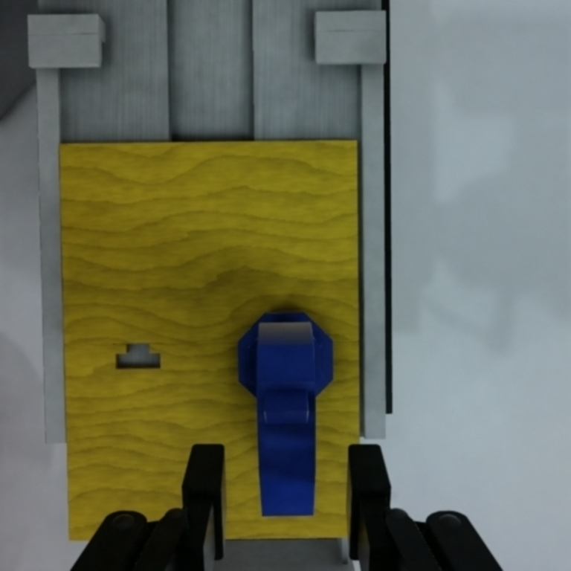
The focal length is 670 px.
Input: Camera distance of the spot at [96, 563]? Report lengths in centimeters. Digits only.
Output: 12.1
Input: Which has more distance from the camera: the spot at [305, 291] or the knight seen at [290, 345]?
Output: spot at [305, 291]
Input: Would you say the spot at [110, 207] lies more than 40 cm from where the camera is?
Output: no
Input: Please tell me the depth of the spot at [353, 314] as seen from the camera. Report lengths in centimeters. Digits only.
Output: 21.7
Input: What's farther from the viewpoint: the spot at [344, 124] or the spot at [433, 277]?
Output: spot at [433, 277]
Input: Tell me the distance between the camera and the spot at [4, 182]. Report lengths in centimeters. Digits only.
Output: 38.9
